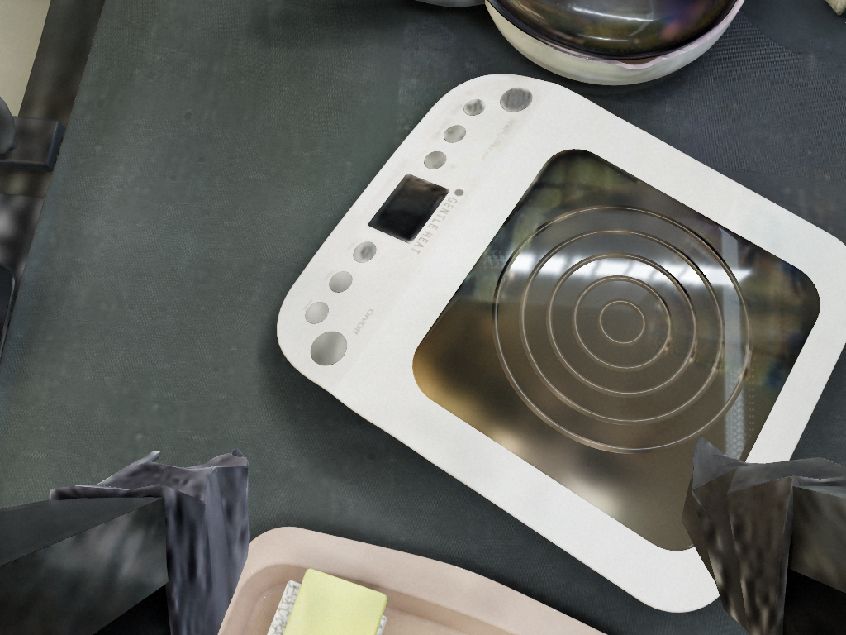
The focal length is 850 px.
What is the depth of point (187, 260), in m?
0.347
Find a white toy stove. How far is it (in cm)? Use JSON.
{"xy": [476, 244], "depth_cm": 31.3}
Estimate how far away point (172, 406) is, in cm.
32.6
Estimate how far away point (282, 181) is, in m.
0.360
